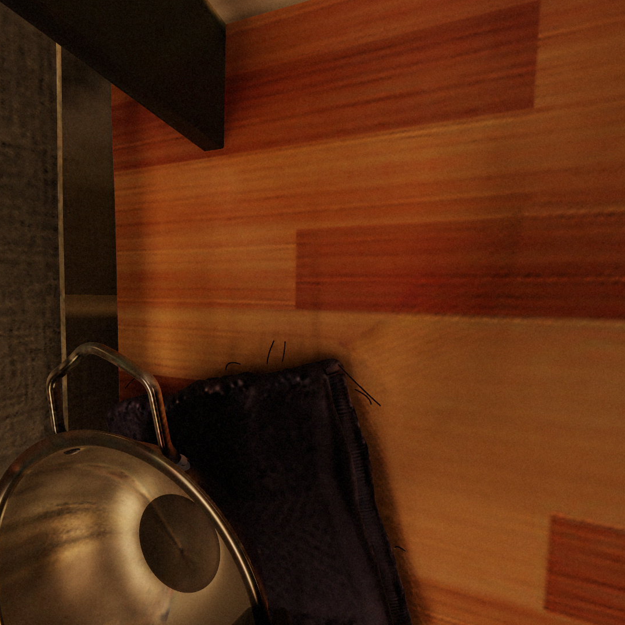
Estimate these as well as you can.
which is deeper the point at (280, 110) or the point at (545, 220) the point at (280, 110)
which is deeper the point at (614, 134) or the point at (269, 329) the point at (269, 329)
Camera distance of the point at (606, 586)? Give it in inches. roughly 4.0 in
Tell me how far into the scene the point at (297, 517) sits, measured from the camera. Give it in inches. roughly 4.6 in
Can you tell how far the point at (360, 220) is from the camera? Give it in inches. roughly 4.8 in
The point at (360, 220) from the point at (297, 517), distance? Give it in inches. roughly 4.0 in
